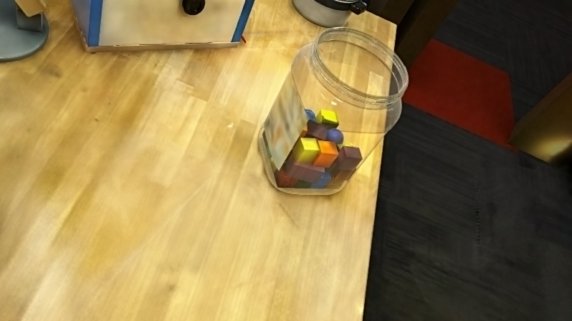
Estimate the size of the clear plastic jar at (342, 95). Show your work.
Real size ≈ 21.8 cm
Edges: (295, 194), (371, 35)
Size in pixels = √((371 − 295)² + (194 − 35)²) = 176 px
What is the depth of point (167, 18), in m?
0.73
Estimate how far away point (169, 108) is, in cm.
71.6
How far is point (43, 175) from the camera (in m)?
0.60
